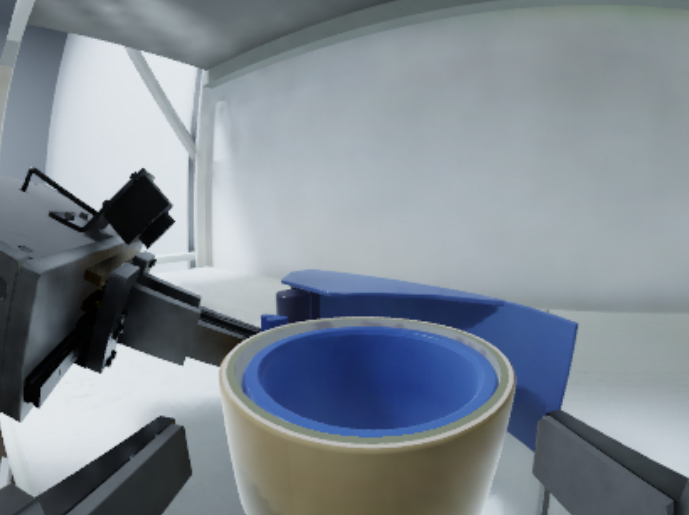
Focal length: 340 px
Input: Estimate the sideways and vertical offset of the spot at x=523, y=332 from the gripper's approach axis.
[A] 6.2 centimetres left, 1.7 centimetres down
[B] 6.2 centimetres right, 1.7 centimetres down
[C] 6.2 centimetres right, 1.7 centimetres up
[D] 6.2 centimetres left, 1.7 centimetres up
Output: [C]
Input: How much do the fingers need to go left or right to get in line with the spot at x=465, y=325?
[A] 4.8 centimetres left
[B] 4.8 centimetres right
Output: [B]
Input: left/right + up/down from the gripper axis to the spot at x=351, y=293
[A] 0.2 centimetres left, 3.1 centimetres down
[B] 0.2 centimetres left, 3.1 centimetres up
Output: [B]
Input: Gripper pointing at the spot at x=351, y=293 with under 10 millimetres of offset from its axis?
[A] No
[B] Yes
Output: [A]
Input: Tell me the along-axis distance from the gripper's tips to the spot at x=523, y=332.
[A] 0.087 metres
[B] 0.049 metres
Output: [B]
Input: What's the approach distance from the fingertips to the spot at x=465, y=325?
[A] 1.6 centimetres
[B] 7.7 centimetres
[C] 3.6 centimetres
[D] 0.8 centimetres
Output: [B]
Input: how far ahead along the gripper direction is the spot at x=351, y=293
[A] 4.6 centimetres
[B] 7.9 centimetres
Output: [B]
